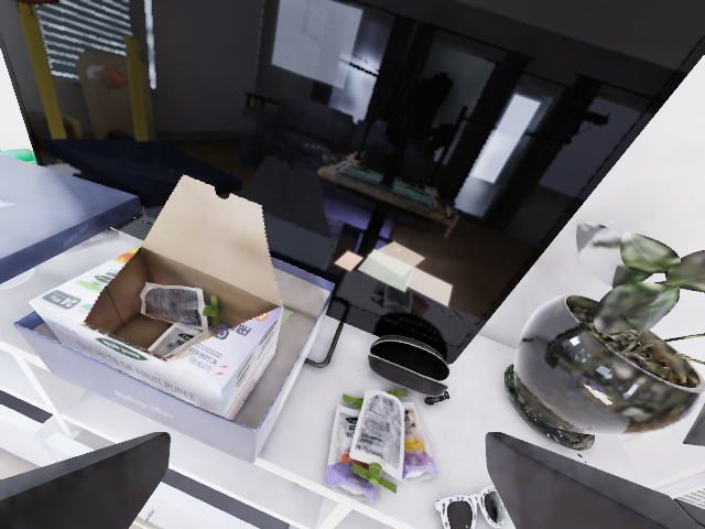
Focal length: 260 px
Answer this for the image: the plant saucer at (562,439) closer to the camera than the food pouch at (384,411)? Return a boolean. false
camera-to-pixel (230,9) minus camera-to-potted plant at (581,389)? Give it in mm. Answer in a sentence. Depth difference is -81mm.
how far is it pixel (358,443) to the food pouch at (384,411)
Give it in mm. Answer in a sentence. It comes to 65mm.
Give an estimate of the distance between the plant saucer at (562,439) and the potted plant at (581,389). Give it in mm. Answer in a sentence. My estimate is 177mm.
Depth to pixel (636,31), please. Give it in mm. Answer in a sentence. The depth is 274mm.
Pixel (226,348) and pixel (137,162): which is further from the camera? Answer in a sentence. My answer is pixel (137,162).
